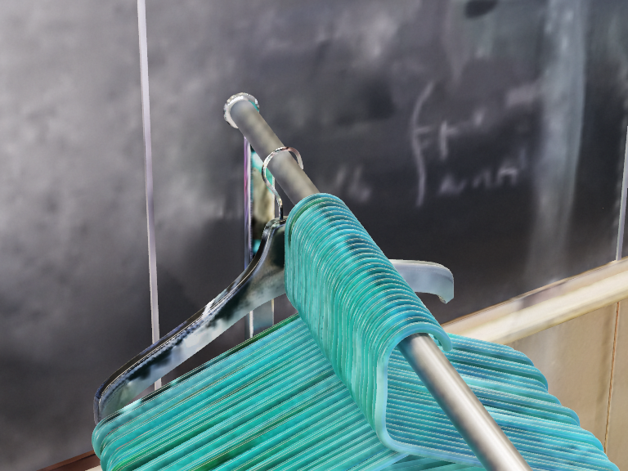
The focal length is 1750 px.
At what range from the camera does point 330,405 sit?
145.0 cm

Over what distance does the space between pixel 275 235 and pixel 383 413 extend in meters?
0.351

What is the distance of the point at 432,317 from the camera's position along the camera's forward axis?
1349 mm

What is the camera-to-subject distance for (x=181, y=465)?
1465mm

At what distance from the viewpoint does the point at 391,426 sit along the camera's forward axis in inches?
54.86

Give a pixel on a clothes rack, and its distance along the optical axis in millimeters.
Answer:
[475,418], 1221 millimeters

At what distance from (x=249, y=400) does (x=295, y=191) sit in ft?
0.647

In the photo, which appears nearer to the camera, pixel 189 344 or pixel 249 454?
pixel 249 454

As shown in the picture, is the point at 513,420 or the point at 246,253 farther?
the point at 246,253

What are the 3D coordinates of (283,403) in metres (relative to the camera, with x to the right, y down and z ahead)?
(-0.026, 0.142, 1.476)

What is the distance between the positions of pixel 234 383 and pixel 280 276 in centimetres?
17.9

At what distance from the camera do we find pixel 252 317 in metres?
1.773

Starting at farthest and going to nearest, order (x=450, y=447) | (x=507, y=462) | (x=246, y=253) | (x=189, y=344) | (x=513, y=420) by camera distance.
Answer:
(x=246, y=253), (x=189, y=344), (x=513, y=420), (x=450, y=447), (x=507, y=462)

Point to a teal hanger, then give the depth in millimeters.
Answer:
(381,364), 1327 millimeters

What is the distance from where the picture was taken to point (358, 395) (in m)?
1.392

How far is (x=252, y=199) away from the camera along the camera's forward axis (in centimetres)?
171.5

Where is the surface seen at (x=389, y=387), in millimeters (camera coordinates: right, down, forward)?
(63, 127, 1469)

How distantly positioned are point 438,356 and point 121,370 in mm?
421

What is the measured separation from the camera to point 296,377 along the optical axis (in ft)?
4.920
